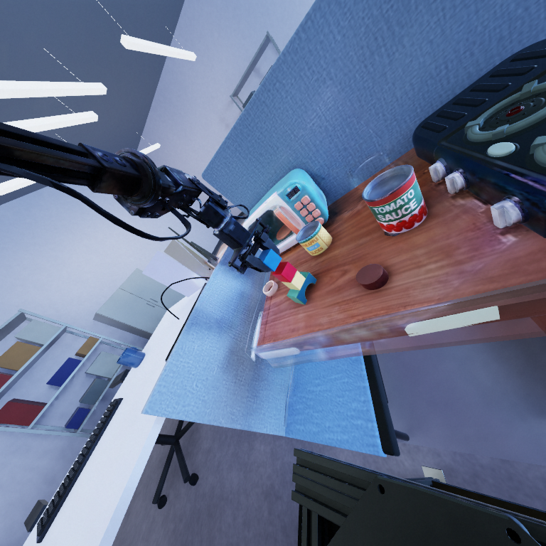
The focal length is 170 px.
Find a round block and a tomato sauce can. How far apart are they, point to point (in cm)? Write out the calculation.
Round block: at (370, 277), depth: about 26.2 cm
Tomato sauce can: at (390, 198), depth: about 24.8 cm
Gap across the image: about 11.7 cm
Depth gap = 26.2 - 24.8 = 1.4 cm
Straight-line distance = sqrt(gap across the image^2 + depth gap^2) = sqrt(11.7^2 + 1.4^2) = 11.8 cm
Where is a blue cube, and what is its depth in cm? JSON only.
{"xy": [271, 256], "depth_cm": 30.0}
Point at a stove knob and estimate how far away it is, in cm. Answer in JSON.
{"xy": [453, 187], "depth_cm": 25.1}
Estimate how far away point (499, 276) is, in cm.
17.8
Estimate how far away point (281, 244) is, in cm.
52.2
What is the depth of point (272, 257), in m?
0.30
